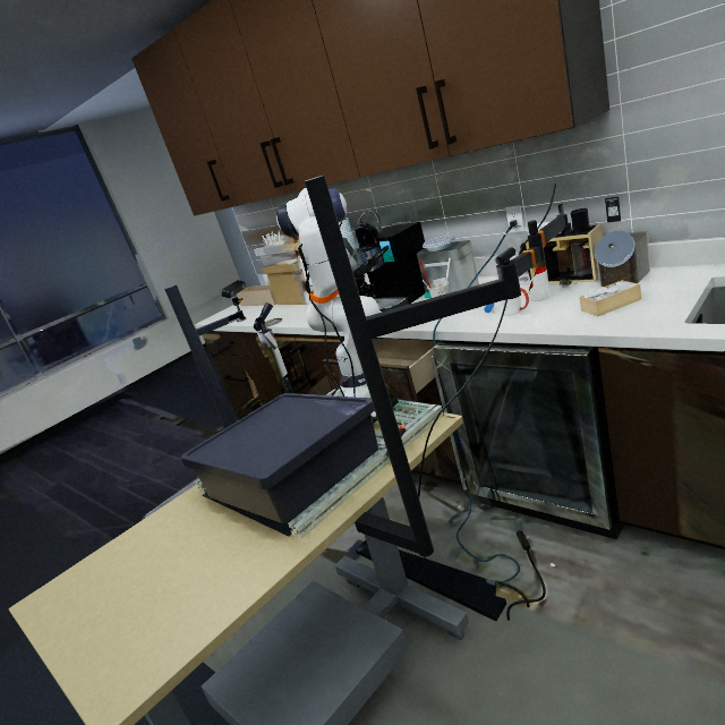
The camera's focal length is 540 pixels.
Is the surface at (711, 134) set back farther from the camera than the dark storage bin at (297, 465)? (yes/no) yes
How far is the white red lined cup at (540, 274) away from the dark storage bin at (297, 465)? ~4 ft
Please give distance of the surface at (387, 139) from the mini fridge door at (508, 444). ~4 ft
